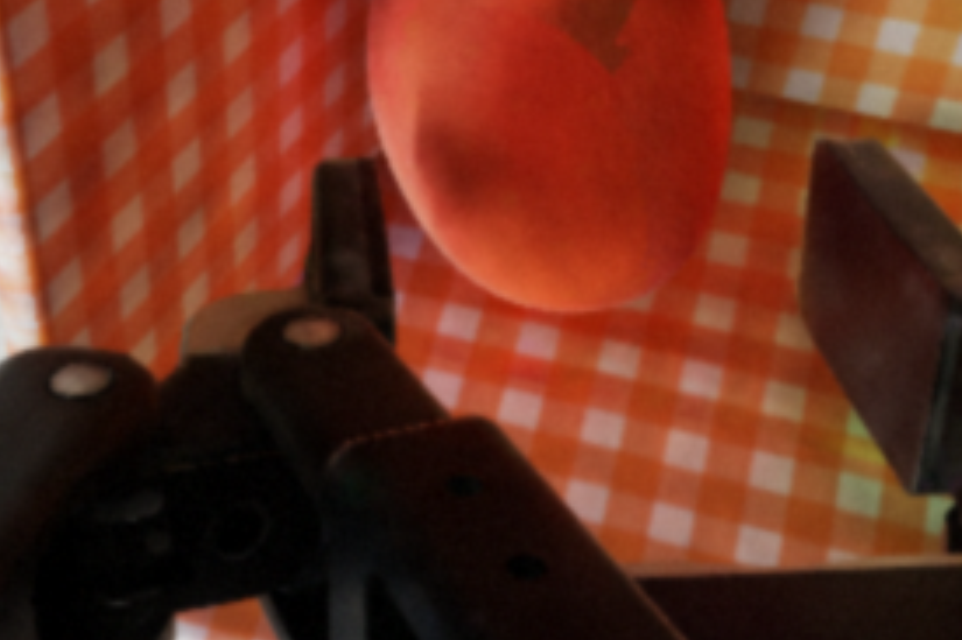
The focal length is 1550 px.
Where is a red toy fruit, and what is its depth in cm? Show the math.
Location: (554, 145)
Opposite edges: (367, 76), (730, 76)
Span in pixels = 730 - 367 = 363 px
Physical span: about 4.3 cm
Distance from the camera = focal length * physical span / span in pixels = 1550 * 4.3 / 363 = 18.4 cm
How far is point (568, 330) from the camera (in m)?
0.205
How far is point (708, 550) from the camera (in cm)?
18.8
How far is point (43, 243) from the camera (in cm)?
15.1
